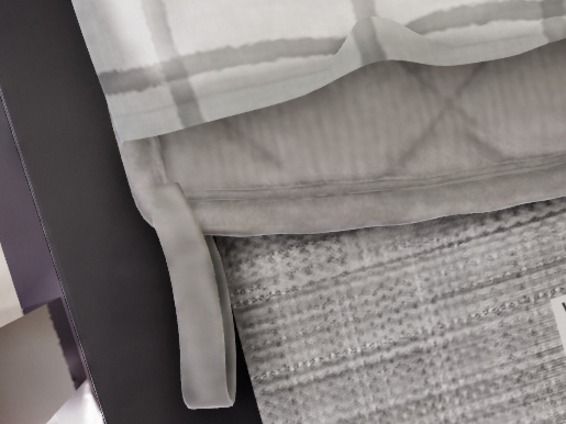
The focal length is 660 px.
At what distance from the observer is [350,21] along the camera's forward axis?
0.399 feet

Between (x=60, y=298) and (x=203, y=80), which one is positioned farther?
(x=60, y=298)

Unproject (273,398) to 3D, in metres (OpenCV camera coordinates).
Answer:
(-0.002, 0.045, 0.160)

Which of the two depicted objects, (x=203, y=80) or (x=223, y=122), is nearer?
(x=203, y=80)

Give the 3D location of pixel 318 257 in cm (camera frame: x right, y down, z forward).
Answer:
(0.8, 1.1, 16.1)

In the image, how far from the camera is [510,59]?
15.5cm

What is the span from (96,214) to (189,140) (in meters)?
0.031

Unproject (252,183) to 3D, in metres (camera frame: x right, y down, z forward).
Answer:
(-0.007, -0.006, 0.151)

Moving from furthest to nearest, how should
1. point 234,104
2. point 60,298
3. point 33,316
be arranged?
point 60,298 > point 33,316 > point 234,104

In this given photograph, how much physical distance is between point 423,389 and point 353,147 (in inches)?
2.43

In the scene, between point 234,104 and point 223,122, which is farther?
point 223,122

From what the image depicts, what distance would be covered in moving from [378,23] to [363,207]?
0.148 feet

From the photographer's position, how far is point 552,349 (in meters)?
0.165

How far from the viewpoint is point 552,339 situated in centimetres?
16.5

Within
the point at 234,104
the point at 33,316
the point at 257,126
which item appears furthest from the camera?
the point at 33,316

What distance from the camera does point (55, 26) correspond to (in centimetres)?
15.8

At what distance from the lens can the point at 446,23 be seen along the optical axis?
125 mm

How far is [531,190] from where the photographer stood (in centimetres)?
15.6

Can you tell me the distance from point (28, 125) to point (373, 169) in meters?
0.083

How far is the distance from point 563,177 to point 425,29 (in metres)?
0.055

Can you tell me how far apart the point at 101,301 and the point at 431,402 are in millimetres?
84

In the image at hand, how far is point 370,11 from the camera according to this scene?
123 millimetres

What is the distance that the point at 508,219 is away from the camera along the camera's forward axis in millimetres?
164
